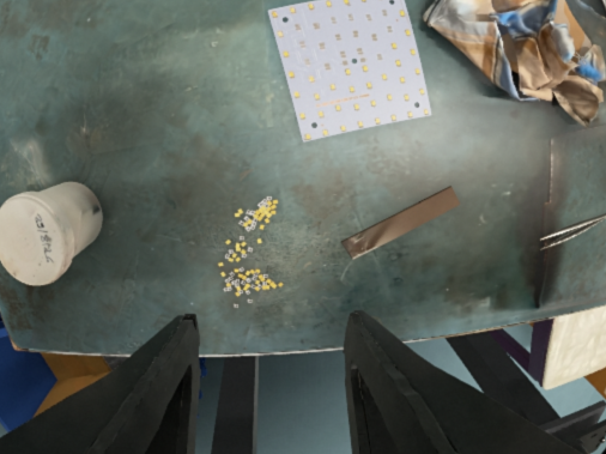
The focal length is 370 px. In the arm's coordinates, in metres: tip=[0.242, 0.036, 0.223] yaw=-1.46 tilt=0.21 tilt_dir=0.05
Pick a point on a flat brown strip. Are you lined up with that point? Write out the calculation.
Flat brown strip: at (352, 244)
Where the gripper would land: (268, 197)
Error right in the picture: about 0.063 m
Error up in the picture: about -0.037 m
Picture right, in the arm's axes = (cos(yaw), sin(yaw)) = (cos(-1.46), sin(-1.46)) = (0.111, -0.994)
Picture up, in the arm's axes = (-sin(yaw), cos(yaw)) = (0.994, 0.111)
Move = error right * picture right + error up * picture up = 0.063 * (0.111, -0.994) + (-0.037) * (0.994, 0.111) = (-0.030, -0.067) m
Goal = tip + move = (0.242, 0.036) + (-0.030, -0.067) = (0.212, -0.031) m
Distance to move = sqrt((-0.030)^2 + (-0.067)^2) = 0.073 m
Lined up (within 0.02 m)? 0.073 >= 0.02, so no
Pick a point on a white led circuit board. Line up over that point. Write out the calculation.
White led circuit board: at (399, 83)
Where the gripper would land: (268, 197)
Error right in the picture: about 0.096 m
Error up in the picture: about 0.086 m
Picture right, in the arm's axes = (cos(yaw), sin(yaw)) = (cos(-1.46), sin(-1.46)) = (0.111, -0.994)
Picture up, in the arm's axes = (-sin(yaw), cos(yaw)) = (0.994, 0.111)
Move = error right * picture right + error up * picture up = 0.096 * (0.111, -0.994) + 0.086 * (0.994, 0.111) = (0.096, -0.086) m
Goal = tip + move = (0.242, 0.036) + (0.096, -0.086) = (0.338, -0.050) m
Distance to move = sqrt(0.096^2 + (-0.086)^2) = 0.129 m
Already lined up (within 0.02 m)? 0.129 >= 0.02, so no
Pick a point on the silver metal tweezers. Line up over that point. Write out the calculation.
Silver metal tweezers: at (586, 225)
Where the gripper would land: (268, 197)
Error right in the picture: about 0.316 m
Error up in the picture: about -0.022 m
Picture right, in the arm's axes = (cos(yaw), sin(yaw)) = (cos(-1.46), sin(-1.46)) = (0.111, -0.994)
Picture up, in the arm's axes = (-sin(yaw), cos(yaw)) = (0.994, 0.111)
Move = error right * picture right + error up * picture up = 0.316 * (0.111, -0.994) + (-0.022) * (0.994, 0.111) = (0.013, -0.317) m
Goal = tip + move = (0.242, 0.036) + (0.013, -0.317) = (0.255, -0.281) m
Distance to move = sqrt(0.013^2 + (-0.317)^2) = 0.317 m
Already lined up (within 0.02 m)? 0.317 >= 0.02, so no
